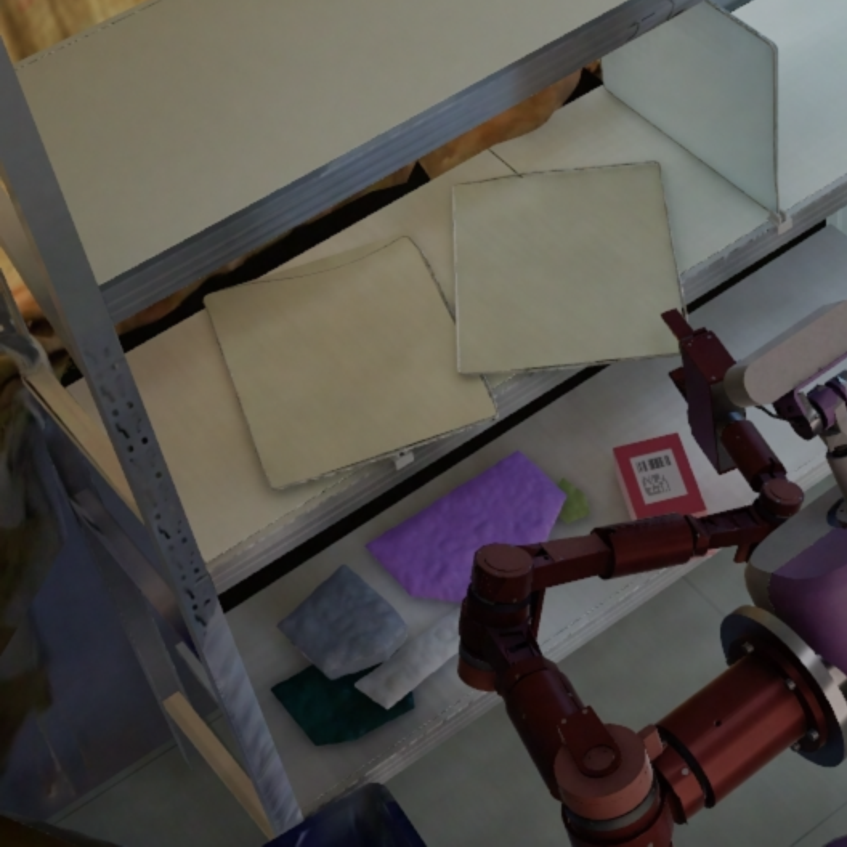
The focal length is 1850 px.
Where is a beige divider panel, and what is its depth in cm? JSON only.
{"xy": [313, 411], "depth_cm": 234.8}
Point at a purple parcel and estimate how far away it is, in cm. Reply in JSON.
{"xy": [453, 525], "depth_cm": 295.7}
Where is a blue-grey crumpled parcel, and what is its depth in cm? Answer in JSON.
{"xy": [331, 620], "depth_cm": 279.8}
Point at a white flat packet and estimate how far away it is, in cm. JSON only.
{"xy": [387, 687], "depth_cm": 275.2}
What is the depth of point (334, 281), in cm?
251.6
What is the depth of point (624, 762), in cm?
163.8
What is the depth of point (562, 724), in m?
1.683
